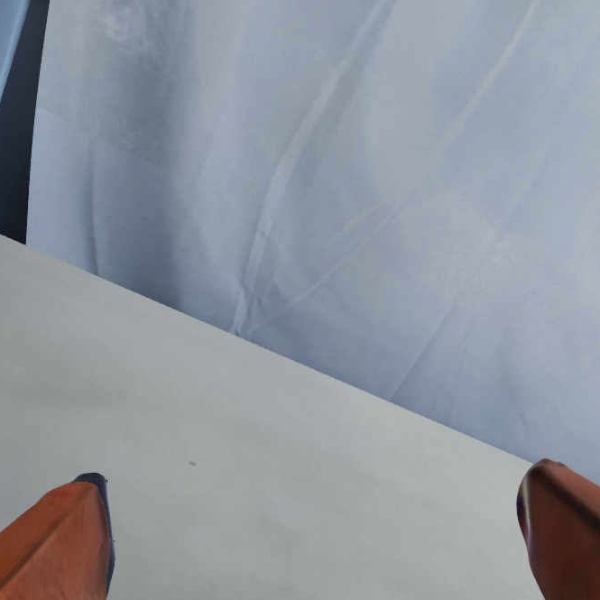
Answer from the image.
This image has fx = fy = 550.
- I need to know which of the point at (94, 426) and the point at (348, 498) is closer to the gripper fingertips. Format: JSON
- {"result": "point at (94, 426)"}
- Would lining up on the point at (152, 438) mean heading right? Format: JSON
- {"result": false}
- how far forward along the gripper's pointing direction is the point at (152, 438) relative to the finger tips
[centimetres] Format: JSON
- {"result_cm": 31.8}
